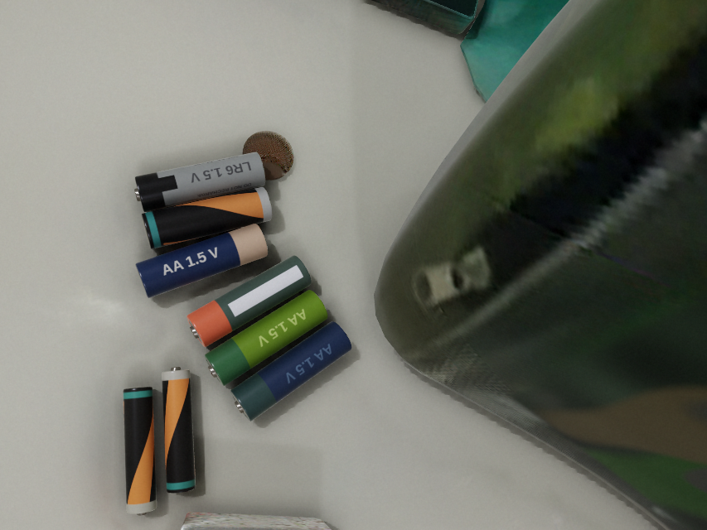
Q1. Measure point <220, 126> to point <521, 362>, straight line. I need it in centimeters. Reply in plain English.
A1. About 15.4 centimetres apart.

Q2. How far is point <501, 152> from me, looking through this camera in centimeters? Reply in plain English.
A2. It's 13.2 centimetres away.

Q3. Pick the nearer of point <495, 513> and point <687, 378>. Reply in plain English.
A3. Point <687, 378> sits closer.

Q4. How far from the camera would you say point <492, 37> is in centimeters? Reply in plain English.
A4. Close to 29.4 centimetres.

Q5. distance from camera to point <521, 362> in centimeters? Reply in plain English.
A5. Maybe 17.8 centimetres.

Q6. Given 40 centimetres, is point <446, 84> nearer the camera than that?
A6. Yes.

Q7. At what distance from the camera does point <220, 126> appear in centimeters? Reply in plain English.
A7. I'd say 24.6 centimetres.

